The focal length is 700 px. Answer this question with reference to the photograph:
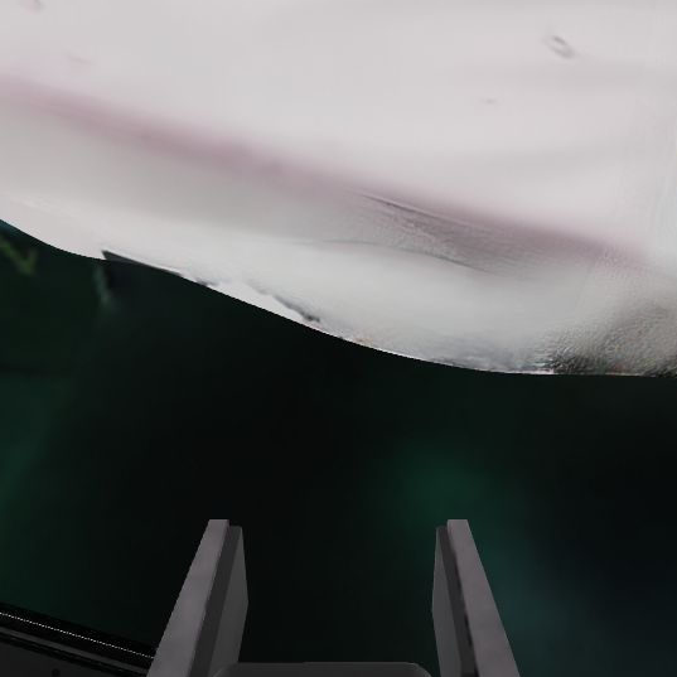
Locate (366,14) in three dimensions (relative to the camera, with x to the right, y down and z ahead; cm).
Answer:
(1.5, -17.3, 37.6)

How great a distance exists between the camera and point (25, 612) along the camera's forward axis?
0.908m

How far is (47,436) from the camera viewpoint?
1.103 meters

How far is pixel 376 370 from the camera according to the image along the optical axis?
110.8 centimetres

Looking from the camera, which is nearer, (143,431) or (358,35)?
(358,35)

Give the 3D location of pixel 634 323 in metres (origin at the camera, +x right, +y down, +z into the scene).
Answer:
(0.159, -0.008, 0.371)

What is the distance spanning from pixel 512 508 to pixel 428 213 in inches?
31.64

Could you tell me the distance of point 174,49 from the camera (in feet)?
1.232

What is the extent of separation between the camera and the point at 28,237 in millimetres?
1161

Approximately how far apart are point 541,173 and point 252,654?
2.987 feet

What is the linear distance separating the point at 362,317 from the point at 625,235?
150 millimetres

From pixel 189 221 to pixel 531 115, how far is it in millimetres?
206

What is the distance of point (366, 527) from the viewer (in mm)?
1065

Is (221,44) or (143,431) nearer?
(221,44)

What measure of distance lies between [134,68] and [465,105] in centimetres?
17.6

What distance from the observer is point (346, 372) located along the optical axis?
110.8 cm

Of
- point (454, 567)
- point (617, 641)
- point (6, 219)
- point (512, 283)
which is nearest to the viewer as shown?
point (454, 567)

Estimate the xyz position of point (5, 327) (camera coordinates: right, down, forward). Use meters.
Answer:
(-0.537, -0.018, 1.136)

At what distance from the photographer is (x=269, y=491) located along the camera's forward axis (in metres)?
1.079

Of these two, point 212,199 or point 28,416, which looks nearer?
point 212,199

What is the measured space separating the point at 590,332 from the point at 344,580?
778 millimetres

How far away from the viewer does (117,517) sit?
3.536ft

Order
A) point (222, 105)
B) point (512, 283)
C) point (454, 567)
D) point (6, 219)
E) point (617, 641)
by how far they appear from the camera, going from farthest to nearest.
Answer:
point (617, 641) > point (6, 219) > point (512, 283) > point (222, 105) > point (454, 567)
